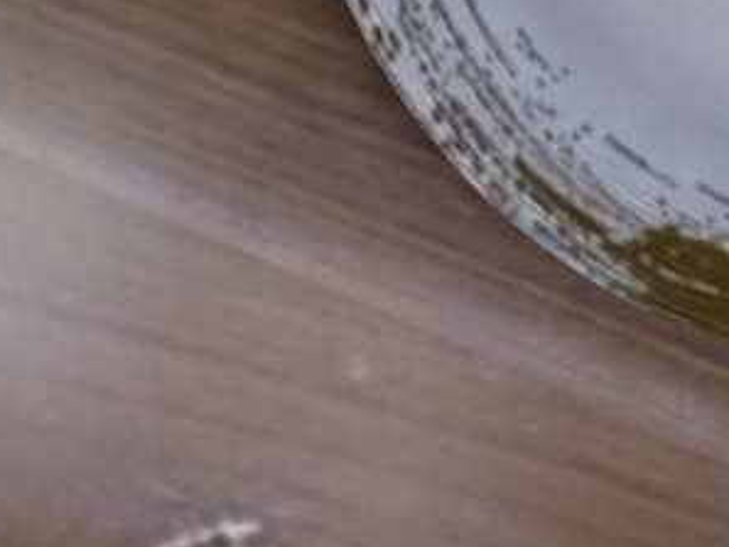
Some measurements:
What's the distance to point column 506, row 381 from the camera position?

461 millimetres

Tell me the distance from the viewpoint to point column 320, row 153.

449 millimetres

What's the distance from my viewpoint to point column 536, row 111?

441 millimetres

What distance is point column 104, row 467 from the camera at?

449 millimetres

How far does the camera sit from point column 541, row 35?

443 millimetres

